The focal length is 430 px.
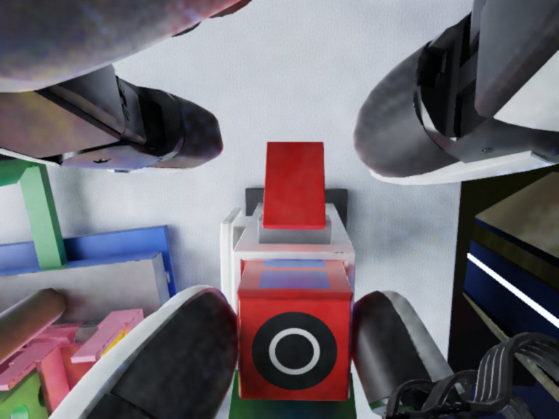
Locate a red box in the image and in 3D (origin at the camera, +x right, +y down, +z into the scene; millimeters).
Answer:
[288,332], at (2, 31, 110)

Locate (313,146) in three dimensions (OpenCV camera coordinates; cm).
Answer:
(1.1, -2.0, 13.6)

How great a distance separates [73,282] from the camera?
0.706 ft

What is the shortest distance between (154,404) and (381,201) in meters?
0.16

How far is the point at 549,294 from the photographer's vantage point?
1.665ft

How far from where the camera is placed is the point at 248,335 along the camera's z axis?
0.363ft

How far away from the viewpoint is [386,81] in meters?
0.10

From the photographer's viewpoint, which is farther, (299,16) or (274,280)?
(299,16)

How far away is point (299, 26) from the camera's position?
20.9 centimetres

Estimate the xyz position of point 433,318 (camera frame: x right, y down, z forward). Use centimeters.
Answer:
(8.3, 5.9, 23.4)

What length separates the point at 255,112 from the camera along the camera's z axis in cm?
21.8

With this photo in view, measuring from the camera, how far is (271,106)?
8.54 inches

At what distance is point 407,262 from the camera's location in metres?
0.23

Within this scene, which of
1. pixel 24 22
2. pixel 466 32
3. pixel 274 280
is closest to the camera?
pixel 24 22

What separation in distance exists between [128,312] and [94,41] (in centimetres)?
19.3

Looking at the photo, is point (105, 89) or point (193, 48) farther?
point (193, 48)

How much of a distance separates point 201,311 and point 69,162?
4.7 cm
